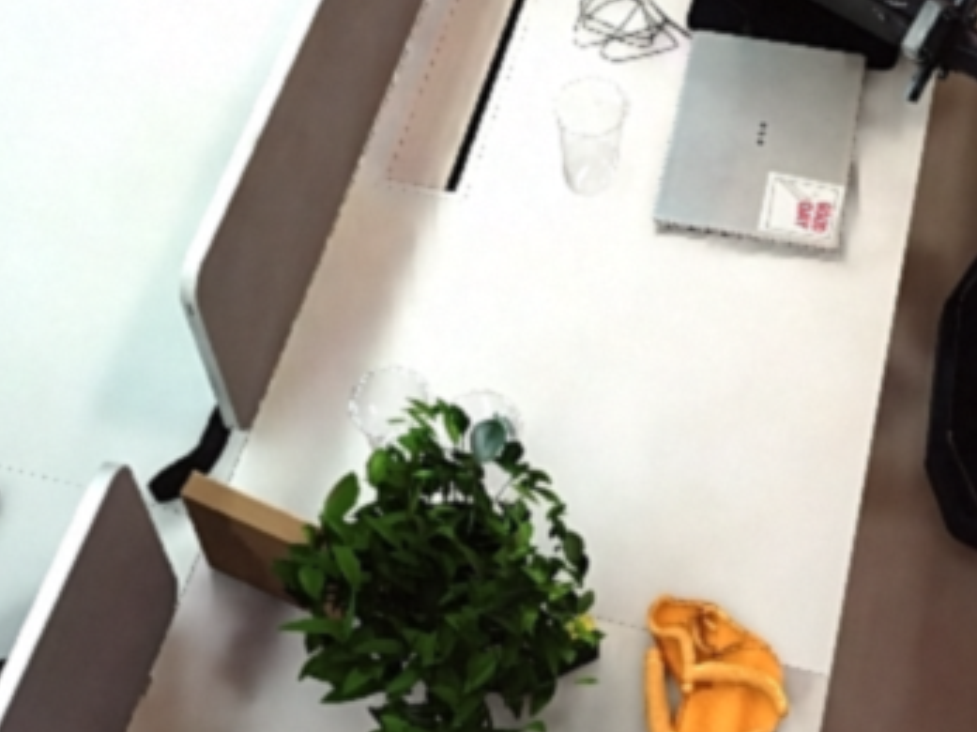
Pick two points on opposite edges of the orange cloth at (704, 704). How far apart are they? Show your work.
Real size ≈ 14.8 cm
Opposite edges: (645, 713), (785, 693)
Size in the image = sqrt((785 - 645)^2 + (713 - 693)^2) = 141 px
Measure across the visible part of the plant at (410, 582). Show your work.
Real size ≈ 28.8 cm
Opposite edges: (324, 511), (551, 699)
Size in the image = sqrt((551 - 324)^2 + (699 - 511)^2) = 295 px
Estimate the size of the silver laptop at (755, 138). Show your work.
Real size ≈ 23.2 cm
Opposite edges: (673, 125), (852, 155)
Size in the image = sqrt((852 - 673)^2 + (155 - 125)^2) = 181 px
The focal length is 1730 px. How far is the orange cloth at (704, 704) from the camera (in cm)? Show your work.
Distance from the camera = focal length * real size / size in the image = 1730 * 14.8 / 141 = 181.6 cm
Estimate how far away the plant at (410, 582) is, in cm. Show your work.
Distance from the camera = focal length * real size / size in the image = 1730 * 28.8 / 295 = 168.9 cm
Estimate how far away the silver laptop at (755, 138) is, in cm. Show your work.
Distance from the camera = focal length * real size / size in the image = 1730 * 23.2 / 181 = 221.7 cm
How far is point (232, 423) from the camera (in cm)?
196.9
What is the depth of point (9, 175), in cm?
227.7
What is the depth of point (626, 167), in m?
2.244
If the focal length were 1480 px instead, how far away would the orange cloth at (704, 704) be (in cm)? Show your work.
Distance from the camera = focal length * real size / size in the image = 1480 * 14.8 / 141 = 155.3 cm
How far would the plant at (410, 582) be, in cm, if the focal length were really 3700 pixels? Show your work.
Distance from the camera = focal length * real size / size in the image = 3700 * 28.8 / 295 = 361.2 cm
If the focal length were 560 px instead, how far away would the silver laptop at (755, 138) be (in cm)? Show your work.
Distance from the camera = focal length * real size / size in the image = 560 * 23.2 / 181 = 71.8 cm
